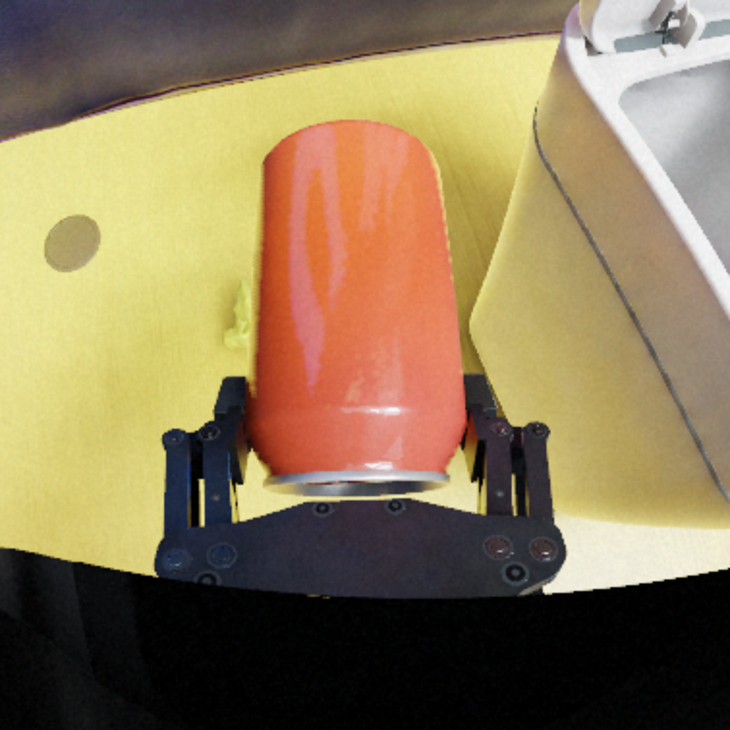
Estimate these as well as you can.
How much is the distance from the red pop can at [375, 323] to point [26, 6]?
a. 3.30 m b. 1.60 m c. 0.77 m d. 0.37 m
d
Is it more than 0.7 m from the camera to point [26, 6]?
a. Yes b. No
b
Length of the straight line joining point [462, 58] and point [651, 159]?
a. 0.25 m b. 0.45 m
b
Seen from the camera, which is farther off, point [462, 58] or point [651, 159]?
a. point [651, 159] b. point [462, 58]
b
How far does point [464, 317] sit from point [56, 66]?
a. 0.84 m b. 0.41 m
b
